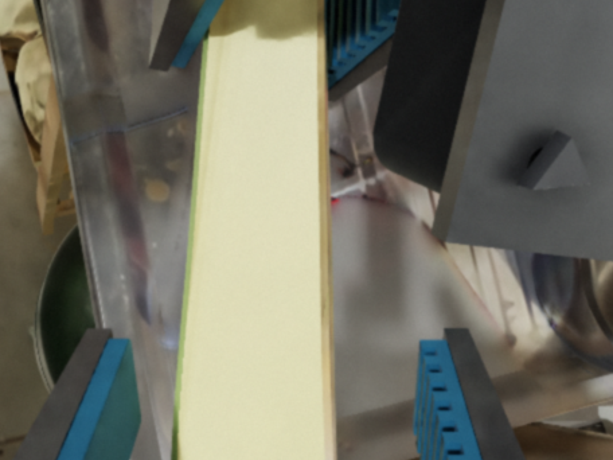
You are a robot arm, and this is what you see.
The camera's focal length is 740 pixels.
Measured from the camera, pixel (x=246, y=269) is 4.7 inches away.
Between pixel (x=571, y=305) and pixel (x=379, y=54), the one that comes first in depth is pixel (x=379, y=54).
distance from pixel (x=379, y=54) to pixel (x=51, y=303) is roughly 34.2 inches
Pixel (x=51, y=303) appears at a camera distance of 36.4 inches.
From the viewpoint, pixel (x=135, y=112) is farther than pixel (x=288, y=355) by approximately 13.0 inches.
